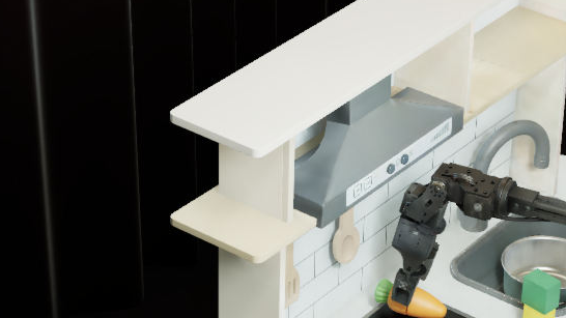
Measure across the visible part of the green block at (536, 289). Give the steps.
Actual size ≈ 4.9 cm
Edge pixels: (523, 282), (558, 301)
Size in the image = √((558 - 523)² + (301 - 282)²) = 40 px
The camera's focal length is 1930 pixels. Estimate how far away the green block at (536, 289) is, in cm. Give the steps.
Distance = focal length · actual size / size in the image = 1930 · 4.9 / 40 = 236.4 cm
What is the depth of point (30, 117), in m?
2.905
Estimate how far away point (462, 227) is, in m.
2.548
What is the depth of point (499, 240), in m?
2.551
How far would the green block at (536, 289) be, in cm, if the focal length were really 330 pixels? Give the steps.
Distance = focal length · actual size / size in the image = 330 · 4.9 / 40 = 40.4 cm
